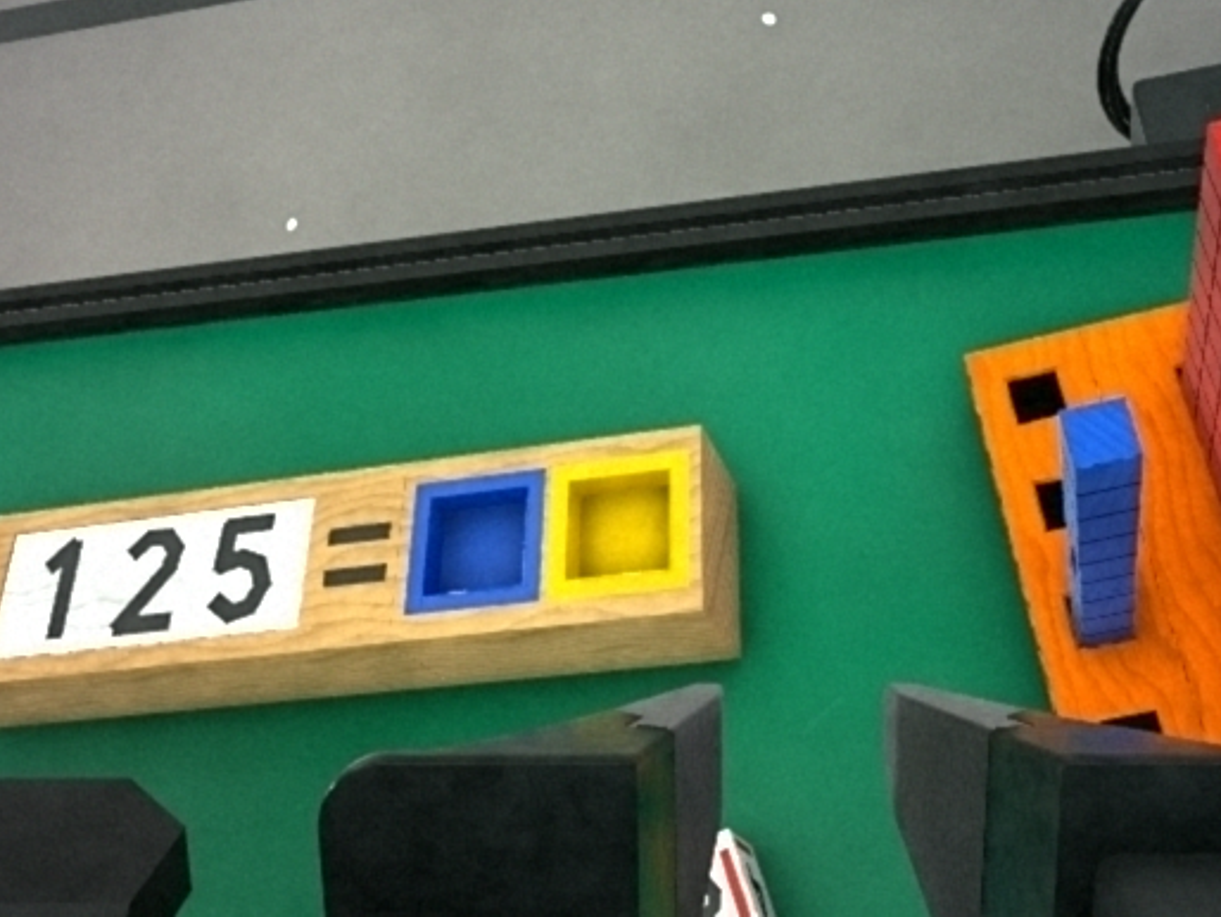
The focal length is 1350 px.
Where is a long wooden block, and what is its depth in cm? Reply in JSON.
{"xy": [568, 516], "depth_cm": 41.2}
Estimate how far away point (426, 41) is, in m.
1.794
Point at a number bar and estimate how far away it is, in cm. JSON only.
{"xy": [200, 571], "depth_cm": 43.6}
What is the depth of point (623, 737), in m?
0.133
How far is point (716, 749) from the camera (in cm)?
17.3
